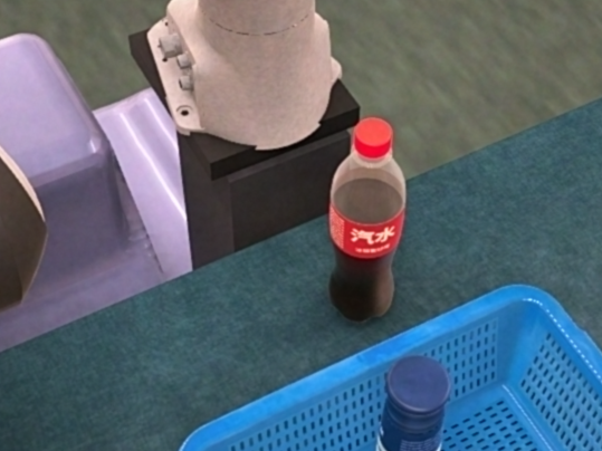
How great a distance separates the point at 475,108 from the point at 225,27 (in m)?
1.223

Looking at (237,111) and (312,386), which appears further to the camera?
(237,111)

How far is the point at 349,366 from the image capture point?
3.096 ft

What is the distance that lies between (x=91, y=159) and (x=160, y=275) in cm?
19.6

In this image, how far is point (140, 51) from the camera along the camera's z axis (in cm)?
127.6

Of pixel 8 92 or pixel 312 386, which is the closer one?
pixel 312 386

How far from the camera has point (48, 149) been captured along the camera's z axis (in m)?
1.185

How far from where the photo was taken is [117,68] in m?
2.311

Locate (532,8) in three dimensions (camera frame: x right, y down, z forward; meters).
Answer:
(0.478, -0.450, 2.434)

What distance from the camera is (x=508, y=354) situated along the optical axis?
3.365 ft

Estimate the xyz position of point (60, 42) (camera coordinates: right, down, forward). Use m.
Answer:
(-0.463, -0.353, 2.353)

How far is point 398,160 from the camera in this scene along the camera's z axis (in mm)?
2174

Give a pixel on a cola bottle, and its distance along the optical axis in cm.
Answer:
[372, 184], 94.5 cm

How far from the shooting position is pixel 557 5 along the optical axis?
2.441 m

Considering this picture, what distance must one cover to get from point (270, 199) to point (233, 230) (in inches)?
2.04

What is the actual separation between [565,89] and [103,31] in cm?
91.3

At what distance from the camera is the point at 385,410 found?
34.37 inches

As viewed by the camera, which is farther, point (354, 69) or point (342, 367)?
point (354, 69)
